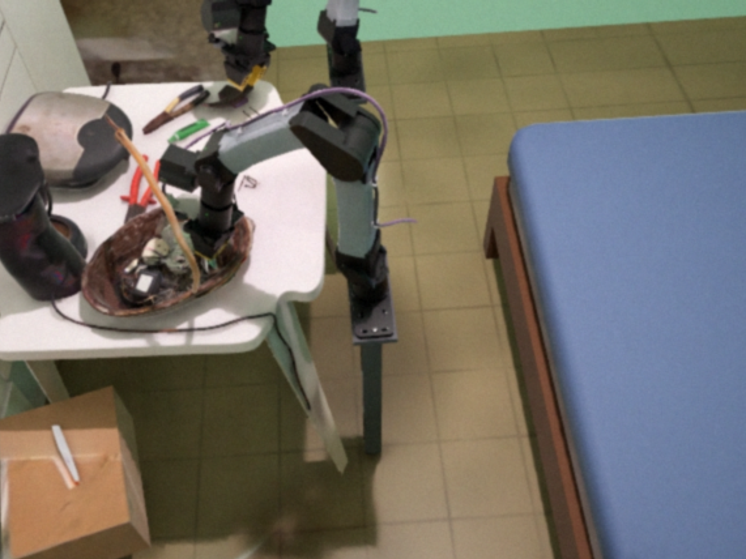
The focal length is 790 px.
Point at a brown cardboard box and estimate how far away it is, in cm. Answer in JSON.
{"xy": [64, 468], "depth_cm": 156.3}
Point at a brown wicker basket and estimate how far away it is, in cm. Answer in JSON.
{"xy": [97, 293], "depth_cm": 146.0}
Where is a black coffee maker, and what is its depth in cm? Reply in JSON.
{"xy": [17, 231], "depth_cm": 133.8}
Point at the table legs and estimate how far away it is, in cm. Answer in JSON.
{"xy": [278, 348], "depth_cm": 153.6}
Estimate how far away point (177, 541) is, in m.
1.94
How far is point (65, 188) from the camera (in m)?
1.65
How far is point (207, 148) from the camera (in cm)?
126.5
